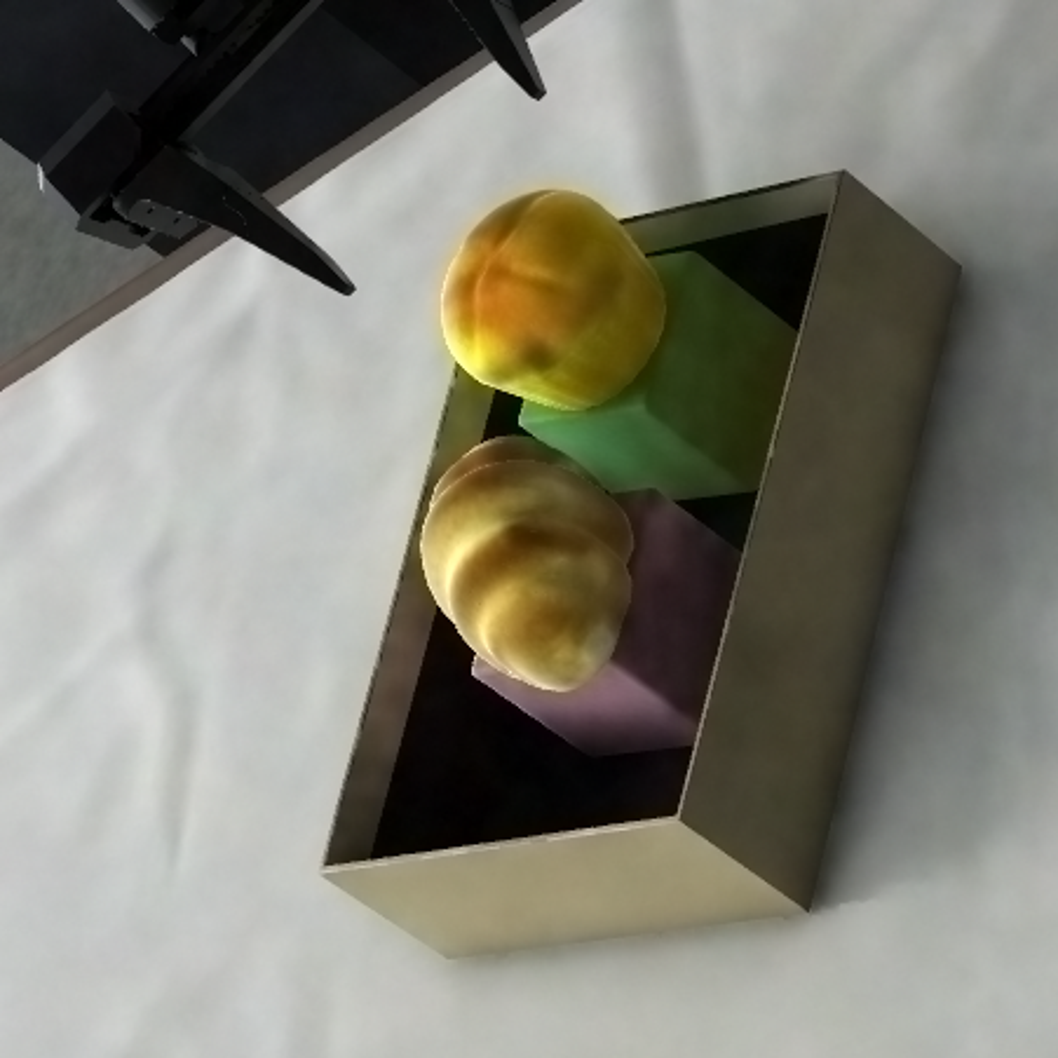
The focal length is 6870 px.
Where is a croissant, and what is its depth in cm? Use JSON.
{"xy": [533, 540], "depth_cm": 216.5}
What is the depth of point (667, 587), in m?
2.209
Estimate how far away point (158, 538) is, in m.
2.475
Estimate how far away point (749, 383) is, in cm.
227.2
